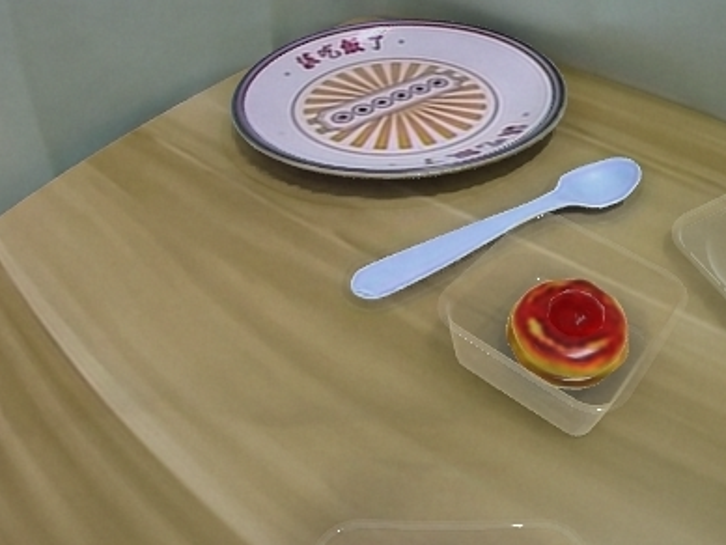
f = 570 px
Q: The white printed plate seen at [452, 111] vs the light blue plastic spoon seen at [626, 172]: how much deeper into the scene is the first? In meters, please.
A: 0.053
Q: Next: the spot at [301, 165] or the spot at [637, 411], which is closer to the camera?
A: spot at [637, 411]
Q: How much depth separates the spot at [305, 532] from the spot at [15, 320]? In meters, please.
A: 0.072
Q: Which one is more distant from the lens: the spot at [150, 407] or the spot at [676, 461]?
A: spot at [150, 407]
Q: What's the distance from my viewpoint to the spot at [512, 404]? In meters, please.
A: 0.187
